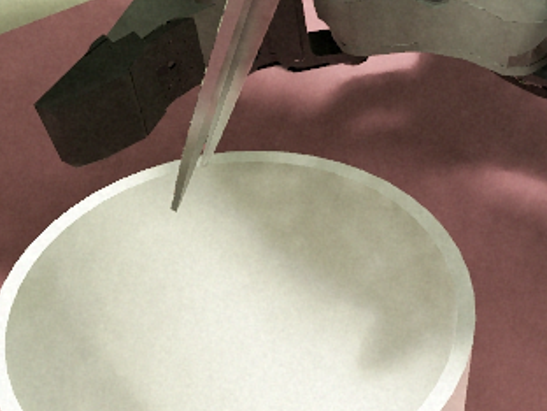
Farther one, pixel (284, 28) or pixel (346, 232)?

Pixel (284, 28)

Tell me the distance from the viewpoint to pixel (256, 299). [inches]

About 12.3 inches

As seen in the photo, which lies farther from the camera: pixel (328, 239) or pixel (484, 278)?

Pixel (484, 278)

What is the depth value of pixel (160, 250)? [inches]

About 11.8 inches

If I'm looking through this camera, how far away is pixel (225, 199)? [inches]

About 11.7 inches

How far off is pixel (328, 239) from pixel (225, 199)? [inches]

About 0.8 inches

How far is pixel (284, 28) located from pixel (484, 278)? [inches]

About 3.6 inches

